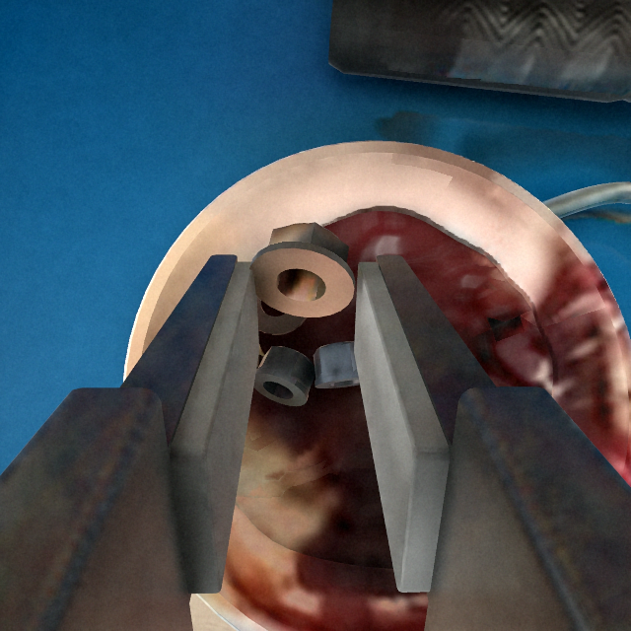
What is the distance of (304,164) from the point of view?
0.378 feet

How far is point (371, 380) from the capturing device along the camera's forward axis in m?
0.07

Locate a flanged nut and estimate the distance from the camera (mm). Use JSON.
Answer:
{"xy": [296, 261], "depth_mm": 78}

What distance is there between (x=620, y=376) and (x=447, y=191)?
0.06 metres

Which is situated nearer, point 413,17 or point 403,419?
point 403,419

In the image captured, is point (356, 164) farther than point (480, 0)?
No

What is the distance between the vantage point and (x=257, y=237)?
0.13 m

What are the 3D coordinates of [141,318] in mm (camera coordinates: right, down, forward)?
(-36, 1, 108)

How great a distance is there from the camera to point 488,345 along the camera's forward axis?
0.450 feet

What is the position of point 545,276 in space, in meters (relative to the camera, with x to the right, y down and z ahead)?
(0.055, -0.009, 0.122)

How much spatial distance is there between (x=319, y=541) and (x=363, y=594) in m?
0.02

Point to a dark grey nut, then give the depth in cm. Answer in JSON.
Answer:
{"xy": [293, 384], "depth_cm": 12.3}

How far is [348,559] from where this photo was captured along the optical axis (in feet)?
0.45

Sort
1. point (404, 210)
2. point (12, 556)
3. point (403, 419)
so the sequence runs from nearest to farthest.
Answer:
point (12, 556), point (403, 419), point (404, 210)

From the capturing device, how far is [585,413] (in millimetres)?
117

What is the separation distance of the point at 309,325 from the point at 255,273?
0.07 meters

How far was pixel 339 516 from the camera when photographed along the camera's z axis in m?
0.14

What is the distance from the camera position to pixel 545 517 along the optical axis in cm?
2.8

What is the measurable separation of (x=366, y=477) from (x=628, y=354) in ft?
0.23
